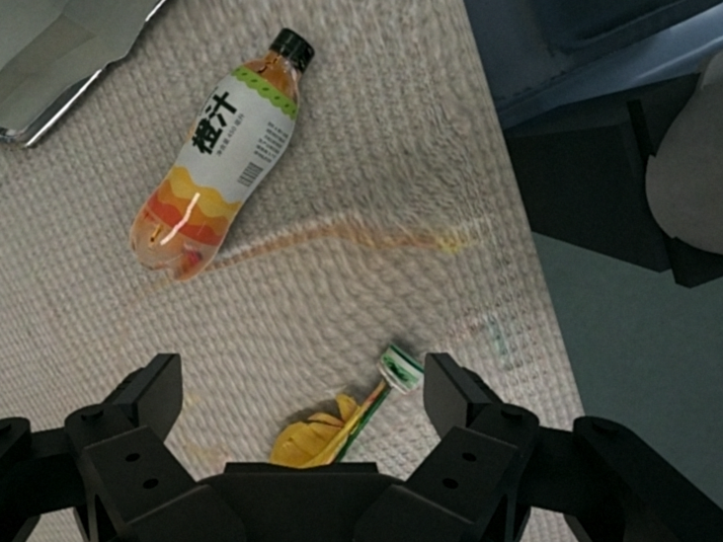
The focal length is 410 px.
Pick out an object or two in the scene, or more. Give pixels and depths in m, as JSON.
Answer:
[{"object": "metal tray", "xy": [14, 144], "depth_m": 0.304}, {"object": "orange drink bottle", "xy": [217, 186], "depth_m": 0.287}]

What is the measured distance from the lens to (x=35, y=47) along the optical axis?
9.25 inches

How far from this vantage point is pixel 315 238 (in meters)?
0.368

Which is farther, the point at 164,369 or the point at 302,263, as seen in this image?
the point at 302,263

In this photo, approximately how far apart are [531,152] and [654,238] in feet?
0.587

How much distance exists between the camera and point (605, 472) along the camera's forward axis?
0.298 feet

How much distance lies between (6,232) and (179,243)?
19.7 cm

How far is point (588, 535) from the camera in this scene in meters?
0.097

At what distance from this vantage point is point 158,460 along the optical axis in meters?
0.071

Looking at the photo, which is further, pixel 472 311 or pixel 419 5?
pixel 472 311

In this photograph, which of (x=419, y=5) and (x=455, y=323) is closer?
(x=419, y=5)

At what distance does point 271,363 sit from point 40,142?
0.947ft

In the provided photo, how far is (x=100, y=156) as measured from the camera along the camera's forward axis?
1.078 ft

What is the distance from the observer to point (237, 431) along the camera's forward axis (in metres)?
0.410

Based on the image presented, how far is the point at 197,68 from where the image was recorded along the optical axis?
0.320 meters

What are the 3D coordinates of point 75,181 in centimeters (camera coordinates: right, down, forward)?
(-25.7, -8.1, 33.1)

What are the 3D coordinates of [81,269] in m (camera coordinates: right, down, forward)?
(-0.264, -0.002, 0.351)

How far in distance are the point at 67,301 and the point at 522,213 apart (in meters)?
0.428
